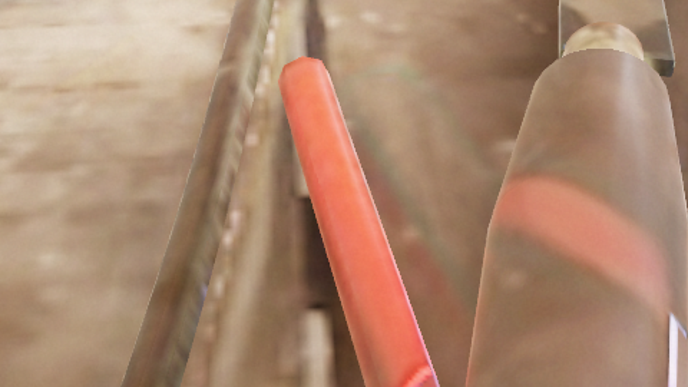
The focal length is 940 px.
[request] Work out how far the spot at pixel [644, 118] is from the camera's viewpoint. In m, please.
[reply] Approximately 0.153 metres.
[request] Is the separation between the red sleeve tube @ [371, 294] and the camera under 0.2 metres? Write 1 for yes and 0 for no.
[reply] 1
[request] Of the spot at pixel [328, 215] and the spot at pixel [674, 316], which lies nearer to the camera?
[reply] That would be the spot at pixel [674, 316].
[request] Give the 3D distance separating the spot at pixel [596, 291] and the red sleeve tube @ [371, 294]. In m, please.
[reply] approx 0.040 metres
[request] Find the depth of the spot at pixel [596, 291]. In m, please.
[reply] Somewhere near 0.121 metres.
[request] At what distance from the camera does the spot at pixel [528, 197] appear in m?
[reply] Around 0.140 metres.
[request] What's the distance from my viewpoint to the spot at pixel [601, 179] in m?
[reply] 0.137 metres.
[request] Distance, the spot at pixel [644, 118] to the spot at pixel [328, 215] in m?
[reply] Straight line: 0.055 metres.
